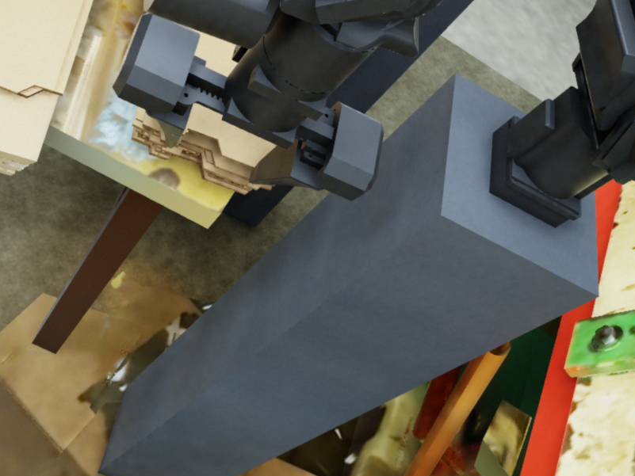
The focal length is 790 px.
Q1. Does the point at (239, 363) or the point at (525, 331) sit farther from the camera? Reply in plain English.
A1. I think the point at (239, 363).

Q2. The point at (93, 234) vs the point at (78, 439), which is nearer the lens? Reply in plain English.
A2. The point at (78, 439) is closer.

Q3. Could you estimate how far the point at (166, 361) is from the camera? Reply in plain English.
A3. The point at (166, 361) sits about 1.066 meters away.

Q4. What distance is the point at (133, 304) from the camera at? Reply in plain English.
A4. The point at (133, 304) sits about 1.332 meters away.

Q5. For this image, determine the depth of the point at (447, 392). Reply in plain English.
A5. 1.226 meters or so.

